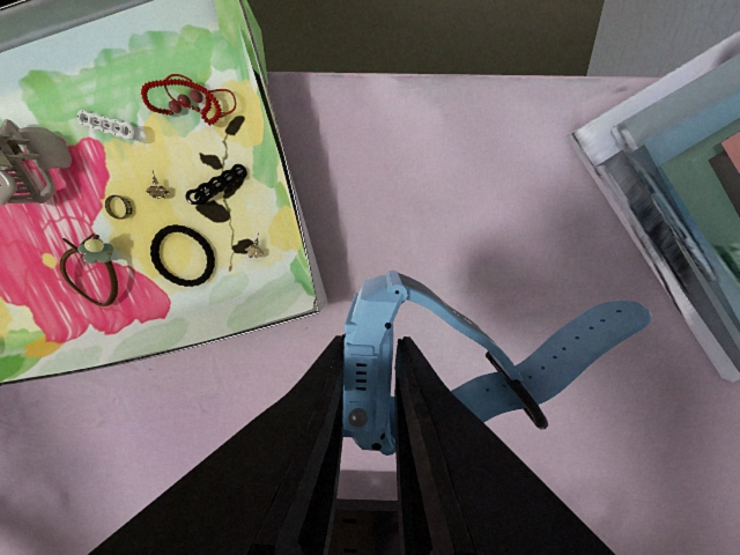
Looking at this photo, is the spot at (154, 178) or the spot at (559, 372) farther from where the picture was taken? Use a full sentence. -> From the camera's viewpoint, the farther of the spot at (154, 178) and the spot at (559, 372) is the spot at (154, 178).
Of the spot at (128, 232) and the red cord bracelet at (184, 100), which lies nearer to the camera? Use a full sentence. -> Comparing the spot at (128, 232) with the red cord bracelet at (184, 100), the nearer to the camera is the red cord bracelet at (184, 100).
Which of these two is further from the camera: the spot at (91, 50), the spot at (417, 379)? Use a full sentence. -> Seen from the camera, of the spot at (91, 50) and the spot at (417, 379) the further one is the spot at (91, 50).
